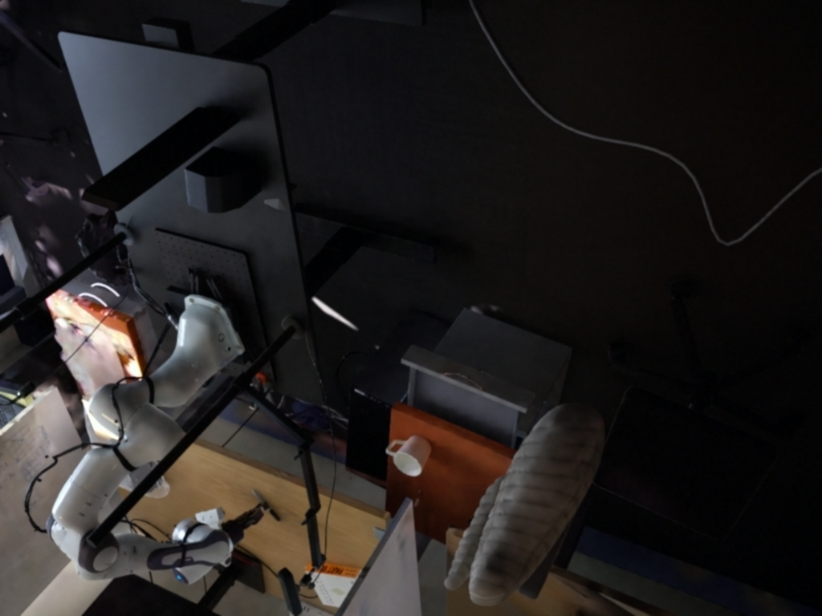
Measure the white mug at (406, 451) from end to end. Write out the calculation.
Physical span ≈ 12.4 cm
Endpoints: (390, 443), (426, 461)
Span in the image = √((426 - 390)² + (461 - 443)²) = 40 px
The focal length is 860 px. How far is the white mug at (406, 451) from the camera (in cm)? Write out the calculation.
Distance from the camera = focal length × physical span / span in the image = 860 × 12.4 / 40 = 266.6 cm
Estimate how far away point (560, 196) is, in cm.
253.4
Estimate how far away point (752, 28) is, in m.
2.014
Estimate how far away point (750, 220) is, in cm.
230.0
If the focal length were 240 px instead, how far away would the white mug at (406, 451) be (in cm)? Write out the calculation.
Distance from the camera = focal length × physical span / span in the image = 240 × 12.4 / 40 = 74.4 cm
